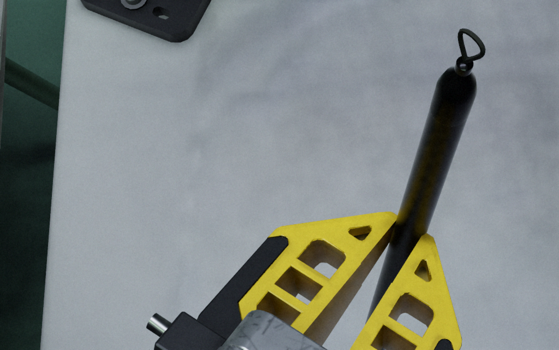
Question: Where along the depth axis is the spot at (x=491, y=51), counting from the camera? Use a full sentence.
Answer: In this image, the depth of the spot at (x=491, y=51) is roughly 0.687 m.

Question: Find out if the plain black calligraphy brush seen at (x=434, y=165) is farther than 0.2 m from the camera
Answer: yes

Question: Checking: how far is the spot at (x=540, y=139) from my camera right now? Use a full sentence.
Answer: Looking through the camera, the spot at (x=540, y=139) is about 0.667 m away.

